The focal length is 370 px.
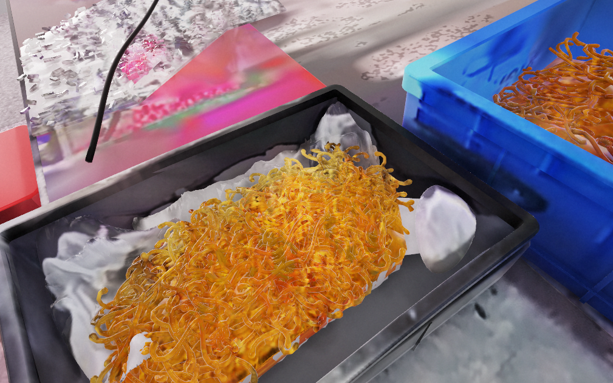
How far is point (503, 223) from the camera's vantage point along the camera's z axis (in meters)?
0.35

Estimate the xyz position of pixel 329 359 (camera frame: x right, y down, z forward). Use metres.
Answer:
(0.022, 0.158, 0.349)

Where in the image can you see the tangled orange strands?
(118, 325)

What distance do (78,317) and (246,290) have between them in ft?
0.57

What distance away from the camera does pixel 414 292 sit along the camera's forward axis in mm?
387

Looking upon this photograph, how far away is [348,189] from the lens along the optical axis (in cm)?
41.3

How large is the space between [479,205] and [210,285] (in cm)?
26.9

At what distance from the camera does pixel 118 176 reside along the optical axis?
0.39 m

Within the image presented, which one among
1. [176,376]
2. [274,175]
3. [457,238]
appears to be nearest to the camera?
[176,376]

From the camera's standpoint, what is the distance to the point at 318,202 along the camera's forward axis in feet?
1.33

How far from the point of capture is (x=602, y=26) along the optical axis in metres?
0.56

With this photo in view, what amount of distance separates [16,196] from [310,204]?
2.446 ft

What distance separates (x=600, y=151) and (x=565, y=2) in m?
0.25

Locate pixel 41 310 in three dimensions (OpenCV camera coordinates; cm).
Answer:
(-24.2, 10.9, 33.7)

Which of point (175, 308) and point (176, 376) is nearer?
point (176, 376)

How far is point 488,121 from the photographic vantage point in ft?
1.14

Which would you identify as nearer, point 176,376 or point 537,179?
point 176,376

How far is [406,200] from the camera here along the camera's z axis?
0.41 metres
